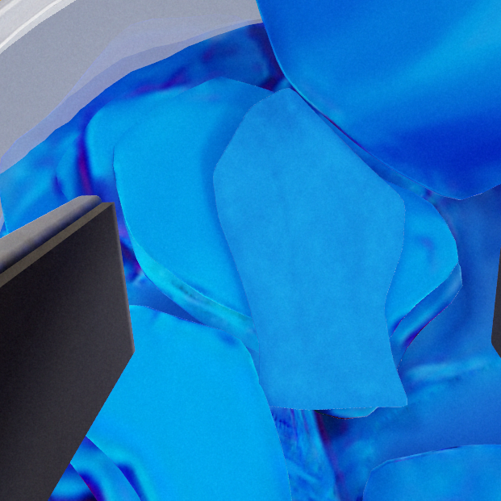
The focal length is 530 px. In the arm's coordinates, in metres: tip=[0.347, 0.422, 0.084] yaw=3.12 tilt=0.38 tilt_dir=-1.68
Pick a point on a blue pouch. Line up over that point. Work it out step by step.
Blue pouch: at (278, 187)
Where the gripper would land: (303, 273)
Error right in the picture ≈ -0.007 m
Error up in the picture ≈ 0.027 m
Picture right, in the arm's axes = (cos(yaw), sin(yaw)) = (cos(3.12), sin(3.12)) = (-1.000, 0.022)
Picture up, in the arm's axes = (-sin(yaw), cos(yaw)) = (-0.022, -1.000)
Move = error right * picture right + error up * picture up = -0.007 * (-1.000, 0.022) + 0.027 * (-0.022, -1.000) = (0.006, -0.027) m
Target = tip + move = (0.347, 0.422) + (0.006, -0.027) = (0.353, 0.395) m
Length of the move = sqrt(0.006^2 + (-0.027)^2) = 0.028 m
Lined up before moving (within 0.02 m)? 0.028 >= 0.02, so no
